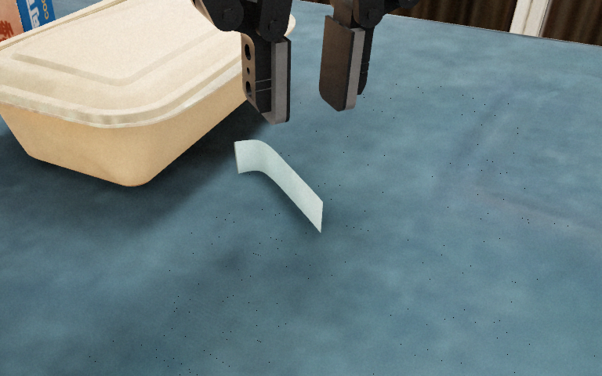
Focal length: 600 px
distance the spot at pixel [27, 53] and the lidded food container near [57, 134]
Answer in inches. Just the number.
1.7

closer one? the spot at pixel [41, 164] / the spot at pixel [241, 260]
spot at pixel [241, 260]

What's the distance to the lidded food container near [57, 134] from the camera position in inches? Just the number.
11.7

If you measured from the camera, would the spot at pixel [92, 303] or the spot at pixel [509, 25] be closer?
spot at pixel [92, 303]

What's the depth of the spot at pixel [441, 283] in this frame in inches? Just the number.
10.2

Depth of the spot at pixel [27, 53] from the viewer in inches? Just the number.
11.6

